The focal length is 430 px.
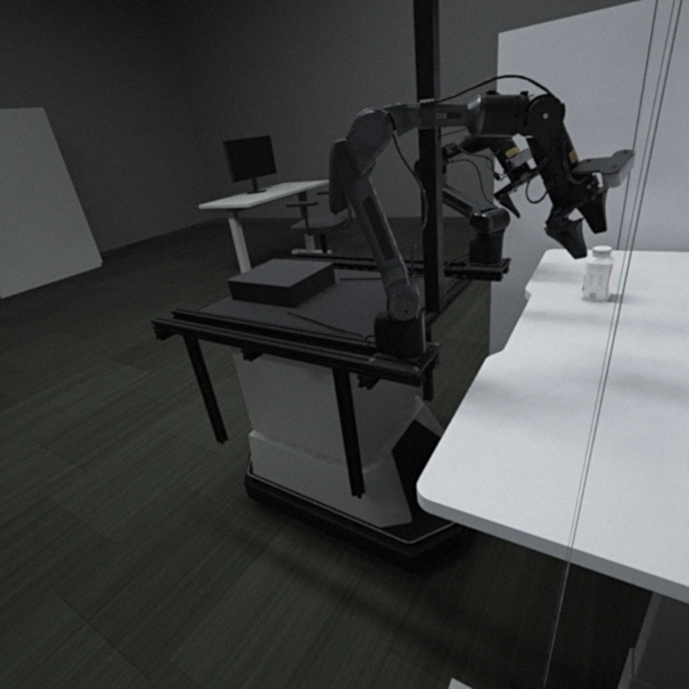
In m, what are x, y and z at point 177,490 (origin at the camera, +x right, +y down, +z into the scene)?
(-0.664, 0.579, 1.703)

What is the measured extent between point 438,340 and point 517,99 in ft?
6.539

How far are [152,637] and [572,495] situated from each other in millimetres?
1223

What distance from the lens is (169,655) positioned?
1148 millimetres

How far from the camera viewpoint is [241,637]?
3.826ft

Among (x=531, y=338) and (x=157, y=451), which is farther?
(x=157, y=451)

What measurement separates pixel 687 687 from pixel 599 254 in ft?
2.660

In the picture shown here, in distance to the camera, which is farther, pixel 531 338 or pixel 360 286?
pixel 360 286

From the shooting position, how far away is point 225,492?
5.440ft

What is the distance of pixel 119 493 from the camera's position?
5.663 ft

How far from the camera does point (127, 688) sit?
1088mm

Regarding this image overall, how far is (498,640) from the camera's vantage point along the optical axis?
1.083 metres

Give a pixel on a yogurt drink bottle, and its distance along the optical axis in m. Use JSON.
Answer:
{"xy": [595, 286], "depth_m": 1.030}

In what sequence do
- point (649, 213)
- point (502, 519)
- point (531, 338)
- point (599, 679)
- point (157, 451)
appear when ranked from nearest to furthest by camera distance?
point (502, 519), point (531, 338), point (599, 679), point (649, 213), point (157, 451)

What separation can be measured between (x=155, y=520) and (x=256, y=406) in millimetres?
611

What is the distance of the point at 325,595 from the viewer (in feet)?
4.081

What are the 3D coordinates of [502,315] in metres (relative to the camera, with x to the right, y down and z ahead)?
(0.627, -0.114, 1.704)

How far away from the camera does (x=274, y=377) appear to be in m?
1.307
